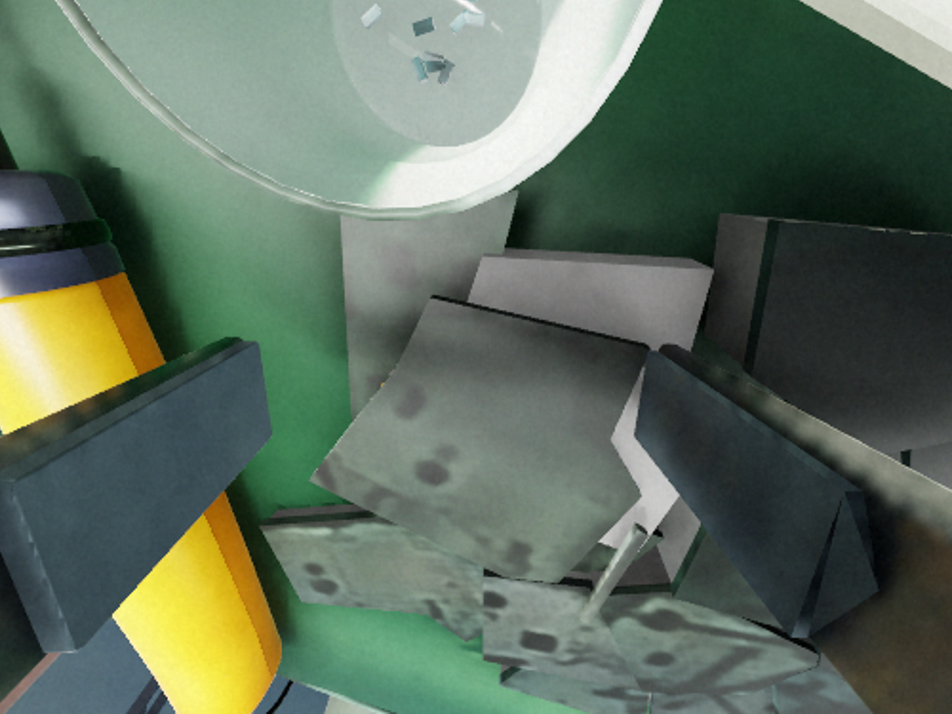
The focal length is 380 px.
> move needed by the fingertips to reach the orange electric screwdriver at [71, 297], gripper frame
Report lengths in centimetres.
8.4 centimeters left, 1.8 centimeters up and 1.2 centimeters forward, gripper frame.
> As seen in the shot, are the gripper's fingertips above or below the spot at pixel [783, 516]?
In the shot, the gripper's fingertips are above the spot at pixel [783, 516].
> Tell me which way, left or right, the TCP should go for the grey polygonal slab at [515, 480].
Pretty sure it's right.
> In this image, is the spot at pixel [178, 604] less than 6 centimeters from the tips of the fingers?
No
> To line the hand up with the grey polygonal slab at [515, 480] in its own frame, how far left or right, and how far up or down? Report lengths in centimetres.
The in-plane displacement from the gripper axis to the grey polygonal slab at [515, 480] amounts to 1.5 centimeters right and 3.3 centimeters down.
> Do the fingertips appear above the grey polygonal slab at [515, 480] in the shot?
Yes.
